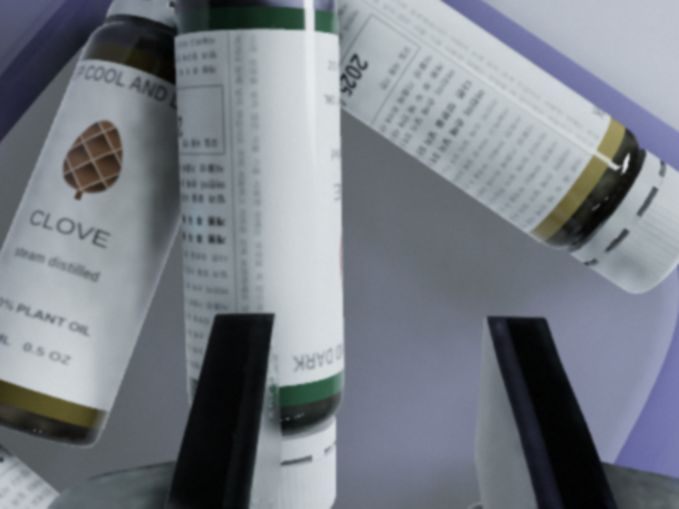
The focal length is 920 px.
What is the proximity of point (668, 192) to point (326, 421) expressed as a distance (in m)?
0.065

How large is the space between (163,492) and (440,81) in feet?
0.272

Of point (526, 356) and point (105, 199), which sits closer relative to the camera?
point (526, 356)

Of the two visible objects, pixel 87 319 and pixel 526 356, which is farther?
pixel 87 319

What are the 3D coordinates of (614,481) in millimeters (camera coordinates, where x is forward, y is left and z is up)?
(87, -26, -21)

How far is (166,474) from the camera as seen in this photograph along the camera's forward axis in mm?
89

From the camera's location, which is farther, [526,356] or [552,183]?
[552,183]

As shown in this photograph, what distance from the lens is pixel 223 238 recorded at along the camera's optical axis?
12.8cm

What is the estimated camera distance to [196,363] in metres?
0.134

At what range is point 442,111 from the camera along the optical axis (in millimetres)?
145

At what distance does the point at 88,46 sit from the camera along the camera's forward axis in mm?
144

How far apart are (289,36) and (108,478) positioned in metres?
0.065

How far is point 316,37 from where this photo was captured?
127 mm

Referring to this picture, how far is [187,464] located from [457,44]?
3.41 inches

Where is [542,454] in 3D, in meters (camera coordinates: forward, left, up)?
(0.086, -0.019, -0.019)

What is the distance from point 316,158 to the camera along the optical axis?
129mm

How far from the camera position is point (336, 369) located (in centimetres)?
13.6

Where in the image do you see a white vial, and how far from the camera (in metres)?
(526,121), 0.144 metres
